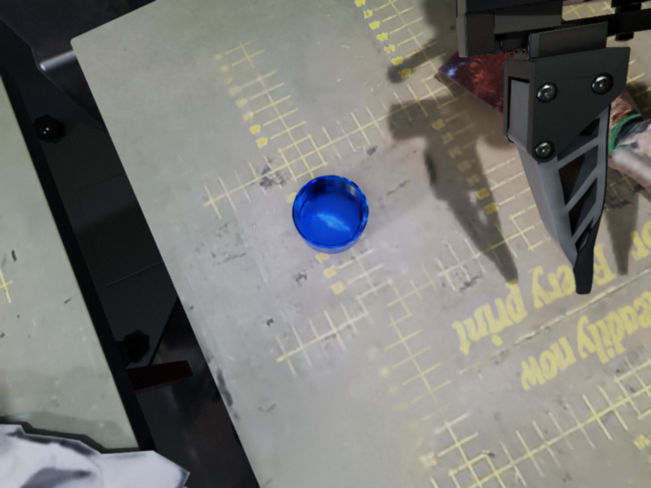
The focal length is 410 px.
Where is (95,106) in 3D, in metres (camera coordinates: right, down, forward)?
(-0.294, -0.176, 0.529)

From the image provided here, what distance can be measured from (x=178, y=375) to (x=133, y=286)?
0.792 ft

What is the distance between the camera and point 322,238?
23.7 centimetres

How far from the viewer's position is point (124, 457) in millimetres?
210

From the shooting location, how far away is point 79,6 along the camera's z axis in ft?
1.353

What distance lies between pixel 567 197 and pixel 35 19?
497mm

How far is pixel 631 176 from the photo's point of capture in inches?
9.21

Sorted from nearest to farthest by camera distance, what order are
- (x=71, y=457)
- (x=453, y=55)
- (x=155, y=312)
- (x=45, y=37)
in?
(x=71, y=457), (x=453, y=55), (x=45, y=37), (x=155, y=312)

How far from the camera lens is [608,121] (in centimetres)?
13.0

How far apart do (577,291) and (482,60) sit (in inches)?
6.05

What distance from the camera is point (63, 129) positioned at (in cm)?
107.6

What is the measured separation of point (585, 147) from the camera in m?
0.135

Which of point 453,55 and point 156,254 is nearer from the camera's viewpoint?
point 453,55

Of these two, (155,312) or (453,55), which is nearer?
(453,55)

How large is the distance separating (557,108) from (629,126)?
15.2 cm

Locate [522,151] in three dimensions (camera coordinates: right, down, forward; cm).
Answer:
(7.3, -3.4, 15.4)

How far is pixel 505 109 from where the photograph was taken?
0.523 feet
